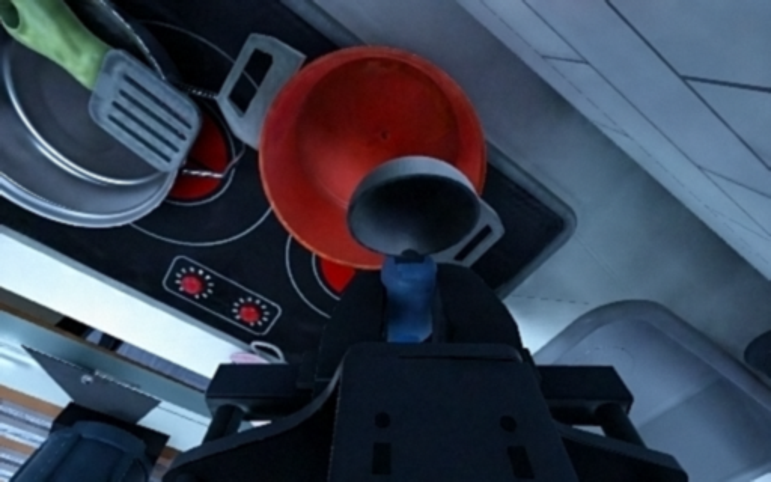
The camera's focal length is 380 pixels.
lateral gap from the gripper to the green handled grey spatula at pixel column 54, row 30: 13 cm left
fingertip plane to the green handled grey spatula: 5 cm
the green handled grey spatula vertical displacement from end effector boresight, wrist camera: 8 cm up
